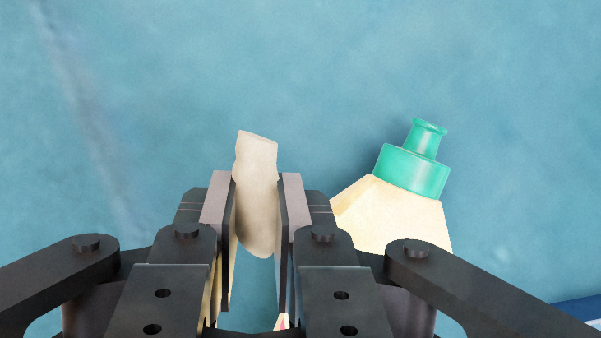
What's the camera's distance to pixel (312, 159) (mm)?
261
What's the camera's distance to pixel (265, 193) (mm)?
146
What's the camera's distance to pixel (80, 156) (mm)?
252
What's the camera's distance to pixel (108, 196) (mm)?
255
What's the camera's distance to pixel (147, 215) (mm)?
258
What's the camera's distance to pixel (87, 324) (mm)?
108
